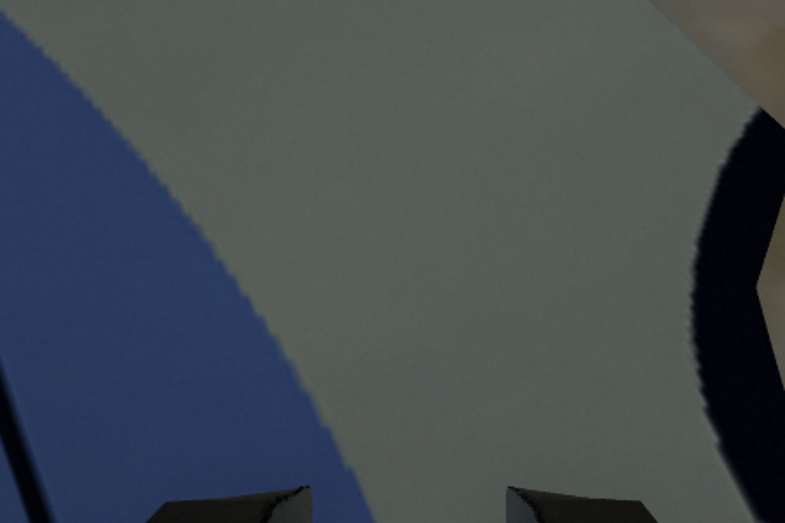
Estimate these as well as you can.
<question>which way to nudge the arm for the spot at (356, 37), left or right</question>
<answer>Left.</answer>
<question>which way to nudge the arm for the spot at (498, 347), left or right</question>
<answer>Right.</answer>
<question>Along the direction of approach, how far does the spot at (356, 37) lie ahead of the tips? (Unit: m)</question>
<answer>About 0.075 m.</answer>
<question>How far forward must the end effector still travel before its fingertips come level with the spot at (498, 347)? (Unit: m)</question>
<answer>About 0.057 m.</answer>
